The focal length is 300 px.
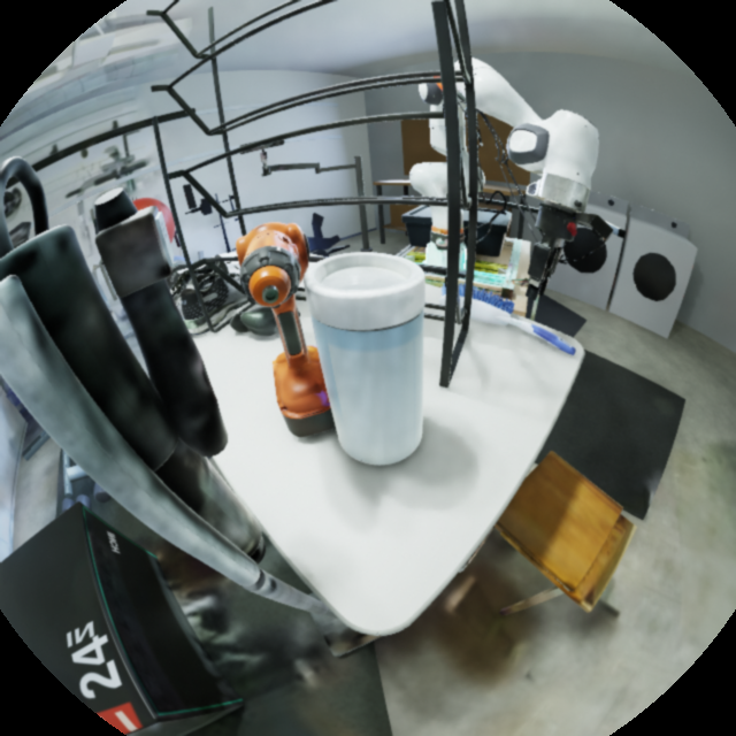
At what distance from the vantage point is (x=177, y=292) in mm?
683

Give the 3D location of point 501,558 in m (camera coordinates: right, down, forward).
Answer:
(0.504, 0.715, 0.907)

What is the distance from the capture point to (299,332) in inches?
14.15

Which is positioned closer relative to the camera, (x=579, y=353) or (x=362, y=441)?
(x=362, y=441)

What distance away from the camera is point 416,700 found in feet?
1.732

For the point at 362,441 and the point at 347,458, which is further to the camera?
the point at 347,458

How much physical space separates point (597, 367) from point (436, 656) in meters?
1.927

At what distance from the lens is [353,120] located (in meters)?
0.282

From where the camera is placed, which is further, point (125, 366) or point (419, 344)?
point (419, 344)

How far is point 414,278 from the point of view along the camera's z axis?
0.234 metres

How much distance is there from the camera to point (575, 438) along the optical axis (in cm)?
126.6

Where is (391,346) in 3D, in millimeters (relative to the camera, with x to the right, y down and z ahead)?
(19, -17, 246)

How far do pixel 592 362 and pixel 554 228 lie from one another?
5.972 feet

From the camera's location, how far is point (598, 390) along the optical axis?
1498mm

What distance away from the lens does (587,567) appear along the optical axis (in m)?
0.416

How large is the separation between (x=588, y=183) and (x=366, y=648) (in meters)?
1.323

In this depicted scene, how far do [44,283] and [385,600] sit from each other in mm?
327
